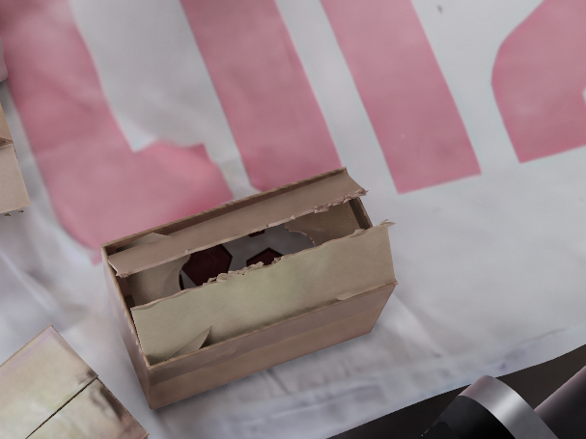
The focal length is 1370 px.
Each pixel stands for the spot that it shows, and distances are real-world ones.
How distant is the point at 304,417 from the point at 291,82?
326 mm

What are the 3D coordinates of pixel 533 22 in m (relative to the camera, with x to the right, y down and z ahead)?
(0.240, -0.196, 1.362)

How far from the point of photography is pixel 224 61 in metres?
1.316

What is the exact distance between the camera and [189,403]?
3.929 ft

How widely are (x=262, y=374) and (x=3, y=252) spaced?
10.10 inches

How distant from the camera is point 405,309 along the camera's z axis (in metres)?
1.247

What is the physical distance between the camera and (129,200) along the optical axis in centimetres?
125.8

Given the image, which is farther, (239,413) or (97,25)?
(97,25)

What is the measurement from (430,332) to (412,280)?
5.1cm

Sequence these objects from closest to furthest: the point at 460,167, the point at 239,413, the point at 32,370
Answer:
the point at 32,370 < the point at 239,413 < the point at 460,167

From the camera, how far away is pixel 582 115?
133.2 centimetres

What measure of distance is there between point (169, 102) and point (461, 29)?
299mm

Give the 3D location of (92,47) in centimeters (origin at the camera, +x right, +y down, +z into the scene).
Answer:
(-19.1, -16.3, 130.9)

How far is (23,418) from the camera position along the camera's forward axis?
1.028 m

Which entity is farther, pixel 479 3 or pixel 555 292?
pixel 479 3

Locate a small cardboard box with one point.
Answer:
(144,263)

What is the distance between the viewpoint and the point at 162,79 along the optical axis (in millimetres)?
1304

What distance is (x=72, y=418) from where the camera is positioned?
1.027m
